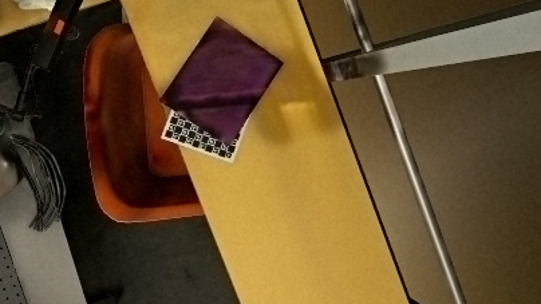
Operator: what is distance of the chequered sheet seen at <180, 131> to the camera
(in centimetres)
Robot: 185 centimetres
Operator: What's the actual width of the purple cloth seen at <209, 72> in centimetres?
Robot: 23 centimetres
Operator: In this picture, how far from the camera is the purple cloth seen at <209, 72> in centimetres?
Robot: 186 centimetres
